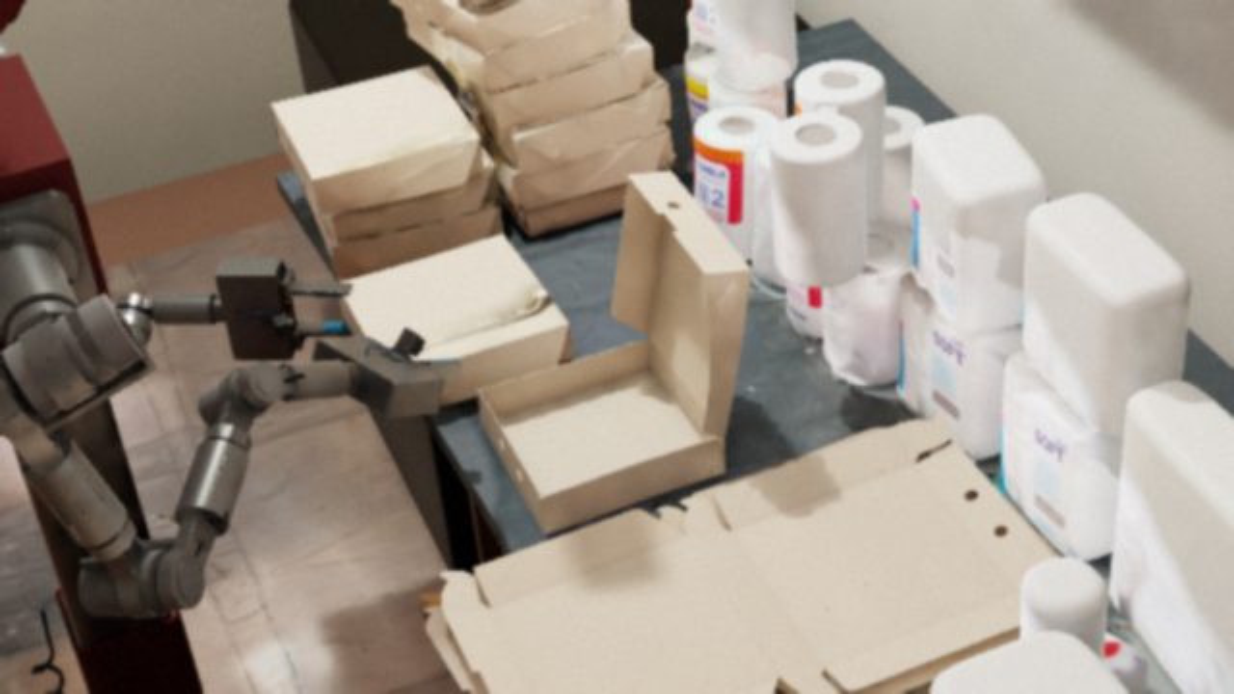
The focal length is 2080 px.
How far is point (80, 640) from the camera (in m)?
2.63
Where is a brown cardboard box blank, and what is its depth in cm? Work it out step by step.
Position in the image: (631, 610)
Edge pixels: (485, 683), (1015, 512)
Size in the image = sqrt((1015 - 485)^2 + (683 - 512)^2) = 557 px
Actual size: about 63.8 cm
Distance = focal length * actual size / size in the image = 2080 * 63.8 / 557 = 238.2 cm
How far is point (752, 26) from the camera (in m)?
2.87
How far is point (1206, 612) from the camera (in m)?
2.11
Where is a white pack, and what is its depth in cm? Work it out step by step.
Position in the image: (980, 249)
Edge pixels: (979, 115), (979, 331)
Size in the image = 331 - 115 = 216 px
Actual size: about 25.2 cm
Distance = focal length * actual size / size in the image = 2080 * 25.2 / 216 = 242.7 cm
